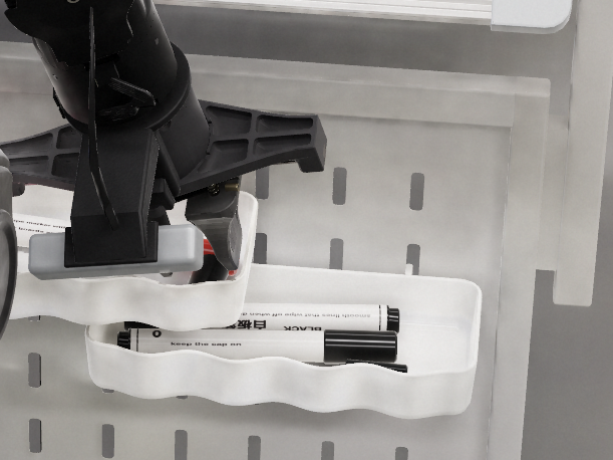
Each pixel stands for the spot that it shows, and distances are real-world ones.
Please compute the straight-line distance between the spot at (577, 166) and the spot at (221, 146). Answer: Roughly 20 centimeters
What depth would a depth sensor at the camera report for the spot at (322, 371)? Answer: Roughly 143 centimeters
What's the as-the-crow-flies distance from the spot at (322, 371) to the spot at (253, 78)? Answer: Roughly 15 centimeters
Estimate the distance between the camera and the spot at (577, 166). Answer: Roughly 146 centimeters
